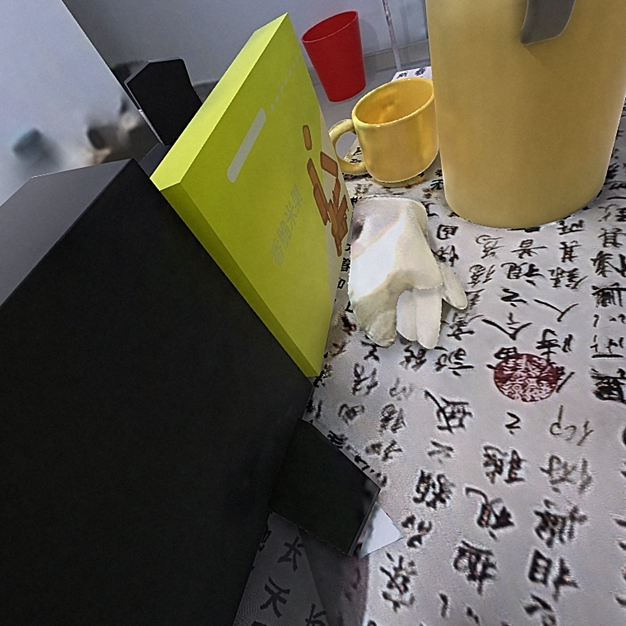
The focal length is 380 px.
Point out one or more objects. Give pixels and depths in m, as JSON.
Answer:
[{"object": "white triangular sheet", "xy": [379, 522], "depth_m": 0.243}, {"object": "white glove", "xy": [387, 250], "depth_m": 0.339}]

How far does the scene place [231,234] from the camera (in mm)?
212

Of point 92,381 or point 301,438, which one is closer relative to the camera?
point 92,381

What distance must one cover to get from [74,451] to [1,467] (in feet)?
0.08

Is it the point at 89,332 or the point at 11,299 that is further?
the point at 89,332

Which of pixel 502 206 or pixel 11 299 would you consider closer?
pixel 11 299

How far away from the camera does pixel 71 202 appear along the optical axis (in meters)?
0.15

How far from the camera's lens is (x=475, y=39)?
0.812ft

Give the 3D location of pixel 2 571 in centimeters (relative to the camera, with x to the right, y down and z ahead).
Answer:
(-10.1, 8.4, 12.4)

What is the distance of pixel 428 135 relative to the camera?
0.41m

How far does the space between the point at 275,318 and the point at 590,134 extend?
0.872 ft

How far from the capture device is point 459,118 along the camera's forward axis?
29.8 cm

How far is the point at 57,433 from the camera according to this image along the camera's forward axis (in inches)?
5.42

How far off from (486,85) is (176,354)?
0.27m

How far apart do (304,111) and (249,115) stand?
0.10 metres

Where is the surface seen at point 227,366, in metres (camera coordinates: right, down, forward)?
(-0.049, 0.031, 0.221)

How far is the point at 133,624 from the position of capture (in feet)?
0.56

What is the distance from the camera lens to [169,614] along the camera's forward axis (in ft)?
0.63
